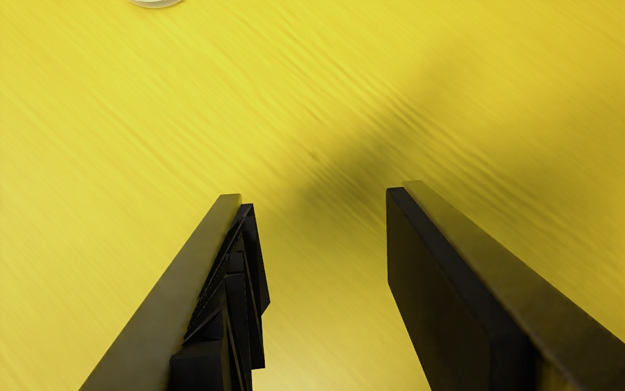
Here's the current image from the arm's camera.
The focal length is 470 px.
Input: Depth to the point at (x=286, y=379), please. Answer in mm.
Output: Roughly 230 millimeters
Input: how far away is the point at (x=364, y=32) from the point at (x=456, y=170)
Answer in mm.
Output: Roughly 103 millimeters
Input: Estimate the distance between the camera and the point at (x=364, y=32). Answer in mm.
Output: Roughly 288 millimeters
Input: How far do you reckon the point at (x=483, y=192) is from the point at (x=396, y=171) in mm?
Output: Roughly 49 millimeters
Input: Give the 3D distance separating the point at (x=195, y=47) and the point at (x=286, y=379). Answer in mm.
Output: Roughly 198 millimeters
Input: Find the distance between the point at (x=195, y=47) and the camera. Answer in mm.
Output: Roughly 284 millimeters
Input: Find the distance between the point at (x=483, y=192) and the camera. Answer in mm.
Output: Roughly 259 millimeters
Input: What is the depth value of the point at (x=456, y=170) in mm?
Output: Roughly 262 millimeters
